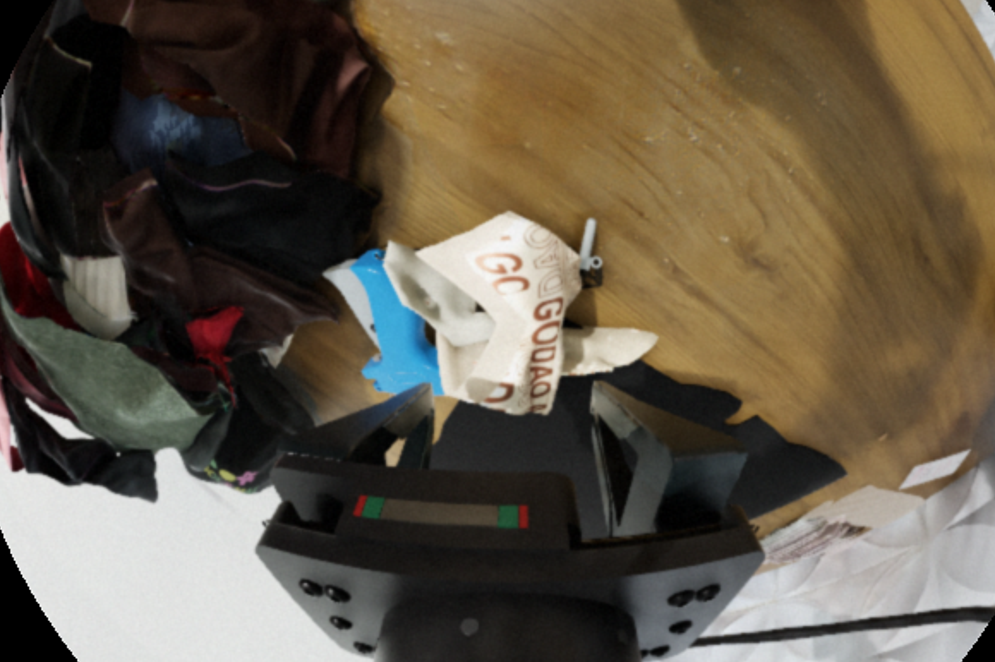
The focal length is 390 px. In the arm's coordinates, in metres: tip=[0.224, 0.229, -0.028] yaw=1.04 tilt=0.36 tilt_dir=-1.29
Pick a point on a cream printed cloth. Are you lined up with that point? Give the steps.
Cream printed cloth: pixel (496, 343)
Where the gripper would land: (535, 339)
Offset right in the picture ≈ -0.017 m
Offset up in the picture ≈ 0.001 m
Picture right, in the arm's axes = (cos(yaw), sin(yaw)) = (cos(1.04), sin(1.04)) = (0.506, 0.862)
Picture up, in the arm's axes = (-sin(yaw), cos(yaw)) = (-0.862, 0.506)
Move = offset right · picture right + offset up · picture up = -0.017 · (0.506, 0.862) + 0.001 · (-0.862, 0.506) = (-0.009, -0.014) m
New position = tip + move = (0.224, 0.229) + (-0.009, -0.014) = (0.215, 0.215) m
Length of the move = √((-0.009)² + (-0.014)²) = 0.017 m
Lined up (within 0.02 m)? 0.017 < 0.02, so yes
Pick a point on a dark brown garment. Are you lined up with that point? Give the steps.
Dark brown garment: pixel (155, 256)
Where the gripper would land: (535, 339)
Offset right in the picture ≈ -0.220 m
Offset up in the picture ≈ 0.055 m
Picture right, in the arm's axes = (cos(yaw), sin(yaw)) = (cos(1.04), sin(1.04)) = (0.506, 0.862)
Picture up, in the arm's axes = (-sin(yaw), cos(yaw)) = (-0.862, 0.506)
Move = offset right · picture right + offset up · picture up = -0.220 · (0.506, 0.862) + 0.055 · (-0.862, 0.506) = (-0.159, -0.162) m
New position = tip + move = (0.224, 0.229) + (-0.159, -0.162) = (0.065, 0.067) m
Length of the move = √((-0.159)² + (-0.162)²) = 0.227 m
Lined up (within 0.02 m)? 0.227 ≥ 0.02, so no
